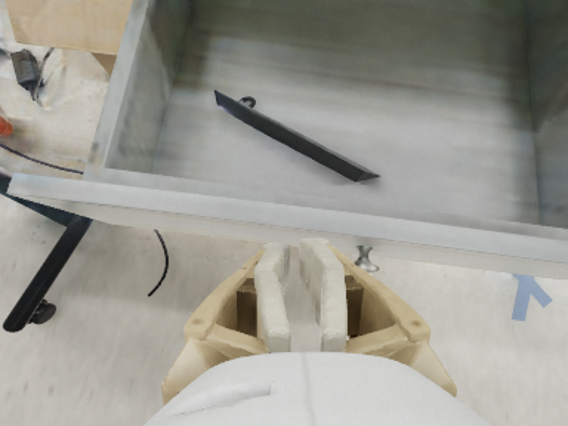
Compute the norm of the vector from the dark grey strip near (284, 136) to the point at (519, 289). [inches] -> 30.3 inches
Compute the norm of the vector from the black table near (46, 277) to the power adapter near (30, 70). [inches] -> 22.8 inches
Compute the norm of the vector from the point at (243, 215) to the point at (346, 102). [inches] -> 9.9 inches
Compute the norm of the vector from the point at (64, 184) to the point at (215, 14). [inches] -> 12.9 inches
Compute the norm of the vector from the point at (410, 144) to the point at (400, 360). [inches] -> 13.6 inches
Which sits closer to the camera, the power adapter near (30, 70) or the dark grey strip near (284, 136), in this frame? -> the dark grey strip
